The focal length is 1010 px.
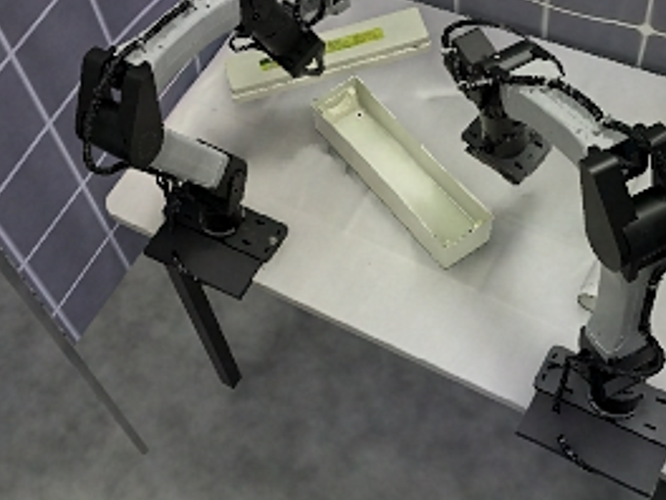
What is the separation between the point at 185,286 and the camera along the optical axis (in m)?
1.837

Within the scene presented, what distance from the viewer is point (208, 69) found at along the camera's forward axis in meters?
1.738

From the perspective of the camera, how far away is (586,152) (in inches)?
40.44

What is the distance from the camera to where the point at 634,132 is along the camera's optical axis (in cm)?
99.6

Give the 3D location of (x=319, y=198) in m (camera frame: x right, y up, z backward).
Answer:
(-0.024, 0.080, -1.576)

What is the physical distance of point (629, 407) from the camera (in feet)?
4.294

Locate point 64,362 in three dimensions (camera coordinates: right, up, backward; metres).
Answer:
(-0.628, -0.262, -2.317)

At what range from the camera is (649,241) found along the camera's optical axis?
1.026m

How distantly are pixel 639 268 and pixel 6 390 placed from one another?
5.438 ft

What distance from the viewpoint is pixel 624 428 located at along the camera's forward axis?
4.362 feet

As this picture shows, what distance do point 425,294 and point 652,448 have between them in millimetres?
367

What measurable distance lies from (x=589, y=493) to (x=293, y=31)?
115.2 centimetres

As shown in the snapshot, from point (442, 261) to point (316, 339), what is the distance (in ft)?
2.815

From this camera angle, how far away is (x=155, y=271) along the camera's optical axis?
7.940 feet

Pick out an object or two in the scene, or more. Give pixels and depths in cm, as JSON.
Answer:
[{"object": "long cream lid", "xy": [266, 79], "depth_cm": 167.0}, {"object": "long cream open box", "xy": [364, 130], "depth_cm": 162.5}]
